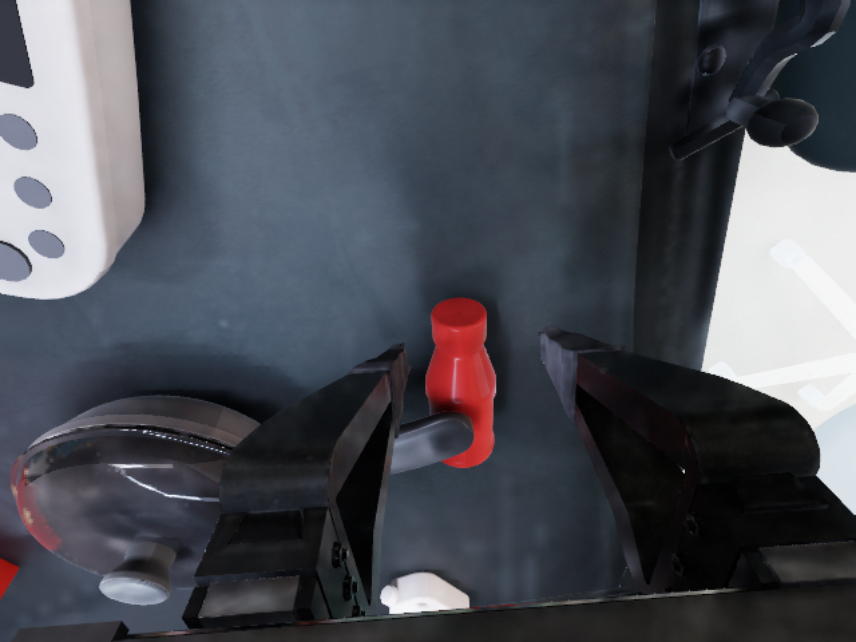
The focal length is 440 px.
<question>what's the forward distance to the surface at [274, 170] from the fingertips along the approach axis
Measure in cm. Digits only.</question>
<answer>2.1</answer>
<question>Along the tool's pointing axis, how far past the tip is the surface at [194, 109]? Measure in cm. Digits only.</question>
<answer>1.9</answer>
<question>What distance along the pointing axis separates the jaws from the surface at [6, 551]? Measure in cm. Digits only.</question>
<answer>3.6</answer>
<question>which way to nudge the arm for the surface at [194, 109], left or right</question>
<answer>left</answer>
